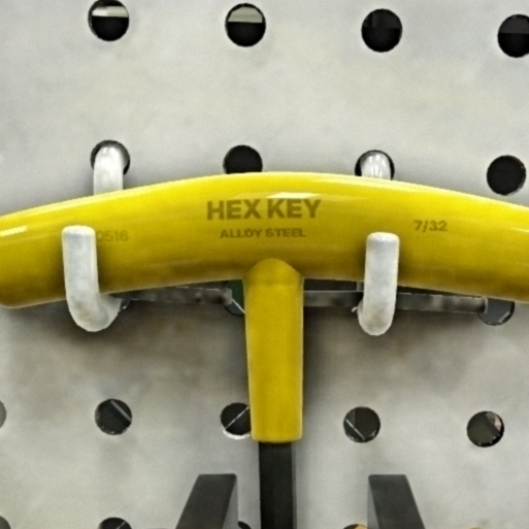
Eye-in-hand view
### How far in front of the tool tip does point (133,101) sit along the gripper's axis, ignoring sideways offset?
approximately 0.018 m

### Figure out the three-component gripper-frame offset to point (10,14).
0.054 m left, 0.093 m up and 0.017 m forward

### Using the camera on my hand, how far up or down is point (135,15) from where I point?
0.093 m up

### How much farther forward along the tool axis is point (135,15) than the fingertips?
approximately 0.017 m

### Is point (135,15) positioned to the left or right of the gripper in this frame?
left

